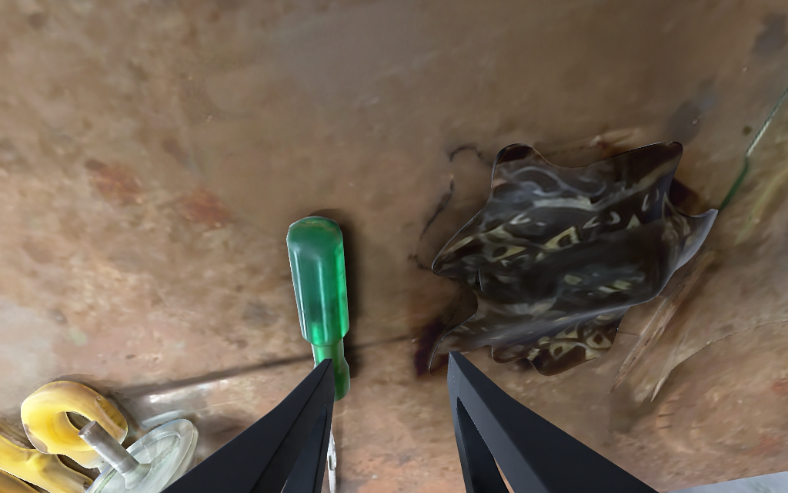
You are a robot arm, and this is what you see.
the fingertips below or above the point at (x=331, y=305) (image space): below
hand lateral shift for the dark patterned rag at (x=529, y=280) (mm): right: 58
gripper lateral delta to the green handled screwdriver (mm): left: 26
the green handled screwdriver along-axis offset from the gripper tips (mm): 32
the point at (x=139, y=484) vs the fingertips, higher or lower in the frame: lower
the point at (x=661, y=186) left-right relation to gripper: right
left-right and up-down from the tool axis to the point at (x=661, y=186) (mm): right: 93, then up: 61
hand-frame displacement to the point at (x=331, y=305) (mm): left: 26, then up: 6, then forward: 32
